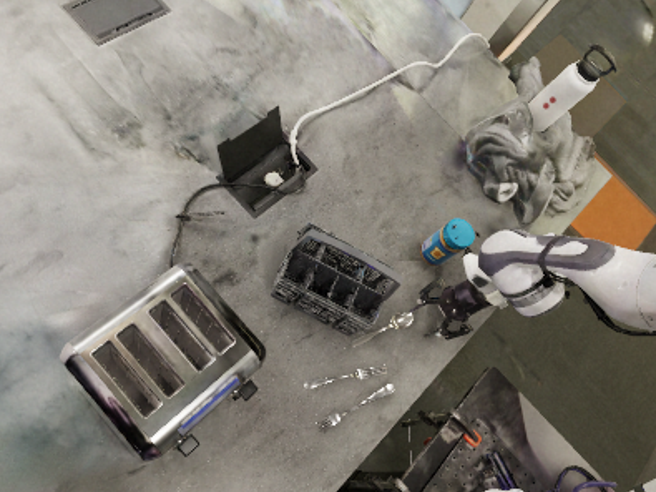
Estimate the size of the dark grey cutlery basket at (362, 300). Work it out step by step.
Real size ~ 23.2 cm
Opposite edges: (285, 256), (383, 306)
Apparent size = sqrt((383 - 285)**2 + (306 - 256)**2) = 110 px
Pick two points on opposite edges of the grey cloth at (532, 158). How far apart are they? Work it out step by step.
Real size ~ 35.9 cm
Opposite edges: (498, 108), (569, 212)
Apparent size = sqrt((569 - 498)**2 + (212 - 108)**2) = 126 px
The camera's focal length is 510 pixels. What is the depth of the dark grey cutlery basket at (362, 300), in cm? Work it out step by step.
Distance from the camera = focal length * real size / apparent size = 510 * 23.2 / 110 = 107.6 cm
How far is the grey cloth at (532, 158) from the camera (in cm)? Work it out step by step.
Distance from the camera = focal length * real size / apparent size = 510 * 35.9 / 126 = 145.3 cm
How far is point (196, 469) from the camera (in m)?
0.984
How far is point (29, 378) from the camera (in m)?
0.955
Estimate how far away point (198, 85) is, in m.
1.264
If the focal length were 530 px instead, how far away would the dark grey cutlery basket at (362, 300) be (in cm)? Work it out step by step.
Distance from the camera = focal length * real size / apparent size = 530 * 23.2 / 110 = 111.8 cm
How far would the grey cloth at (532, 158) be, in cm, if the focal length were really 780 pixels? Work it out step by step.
Distance from the camera = focal length * real size / apparent size = 780 * 35.9 / 126 = 222.2 cm
